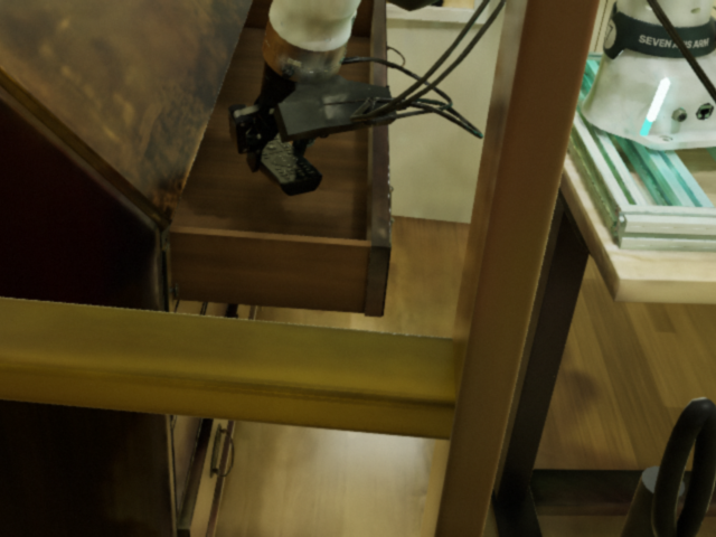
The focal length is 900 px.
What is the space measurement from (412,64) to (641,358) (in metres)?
0.914

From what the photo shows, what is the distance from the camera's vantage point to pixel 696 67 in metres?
1.017

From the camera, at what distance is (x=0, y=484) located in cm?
111.0

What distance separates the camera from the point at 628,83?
1.102 m

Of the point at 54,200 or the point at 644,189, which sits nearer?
the point at 54,200

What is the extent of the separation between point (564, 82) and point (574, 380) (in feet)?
5.841

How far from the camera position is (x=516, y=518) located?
4.922ft

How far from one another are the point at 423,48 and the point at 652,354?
36.58 inches

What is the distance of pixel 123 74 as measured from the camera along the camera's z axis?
1007 millimetres

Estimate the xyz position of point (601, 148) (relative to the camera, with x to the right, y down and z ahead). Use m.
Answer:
(0.305, -0.151, 1.135)

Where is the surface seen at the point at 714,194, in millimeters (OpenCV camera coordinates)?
(439, -92, 1115)

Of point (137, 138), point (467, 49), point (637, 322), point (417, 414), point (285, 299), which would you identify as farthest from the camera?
point (637, 322)

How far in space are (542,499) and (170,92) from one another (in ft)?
3.087

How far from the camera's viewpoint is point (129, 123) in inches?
37.68

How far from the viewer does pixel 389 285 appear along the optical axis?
89.81 inches

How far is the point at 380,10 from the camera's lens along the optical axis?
1622 mm

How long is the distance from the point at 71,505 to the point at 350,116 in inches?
23.86

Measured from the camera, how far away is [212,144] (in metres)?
1.324

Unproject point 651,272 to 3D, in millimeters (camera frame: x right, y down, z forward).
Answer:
(312, 4, 960)

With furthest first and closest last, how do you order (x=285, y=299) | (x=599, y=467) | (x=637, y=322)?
(x=637, y=322) → (x=599, y=467) → (x=285, y=299)

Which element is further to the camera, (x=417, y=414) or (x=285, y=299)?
(x=285, y=299)

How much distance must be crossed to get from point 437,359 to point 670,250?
63.4 cm

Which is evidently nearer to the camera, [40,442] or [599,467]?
[40,442]
